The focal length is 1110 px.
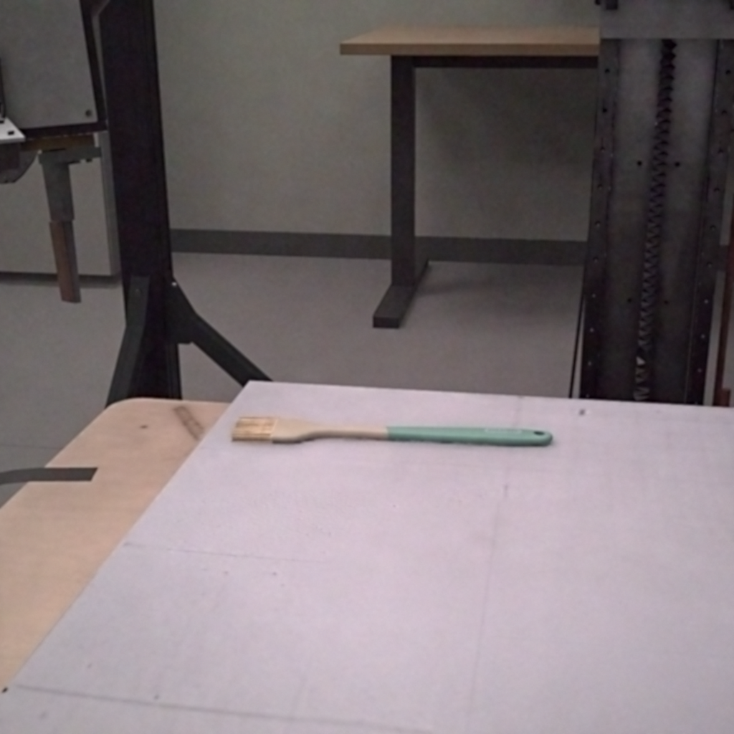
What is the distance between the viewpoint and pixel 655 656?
488 millimetres

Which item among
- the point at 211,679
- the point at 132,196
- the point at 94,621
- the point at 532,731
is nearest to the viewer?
the point at 532,731

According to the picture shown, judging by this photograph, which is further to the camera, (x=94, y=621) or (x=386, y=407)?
(x=386, y=407)

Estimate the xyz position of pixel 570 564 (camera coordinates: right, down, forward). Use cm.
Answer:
(10.3, 10.0, 56.4)

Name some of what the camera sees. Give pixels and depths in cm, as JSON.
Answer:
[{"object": "green-handled kitchen utensil", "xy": [247, 433], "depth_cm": 70.9}]

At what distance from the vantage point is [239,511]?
2.040ft

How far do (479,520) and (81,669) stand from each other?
229 mm

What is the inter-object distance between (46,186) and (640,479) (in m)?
0.385

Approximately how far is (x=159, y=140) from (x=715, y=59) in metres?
1.153

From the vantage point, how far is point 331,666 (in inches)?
19.06

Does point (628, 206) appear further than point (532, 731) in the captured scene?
Yes

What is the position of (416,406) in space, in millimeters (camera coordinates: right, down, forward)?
(34, 27, 764)

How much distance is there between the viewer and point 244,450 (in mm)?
699

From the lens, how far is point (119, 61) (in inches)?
76.71

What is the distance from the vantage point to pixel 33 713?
17.96 inches

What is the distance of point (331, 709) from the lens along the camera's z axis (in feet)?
1.497

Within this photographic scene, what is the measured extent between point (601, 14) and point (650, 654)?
78.8cm

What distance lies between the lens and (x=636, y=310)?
126.8 cm
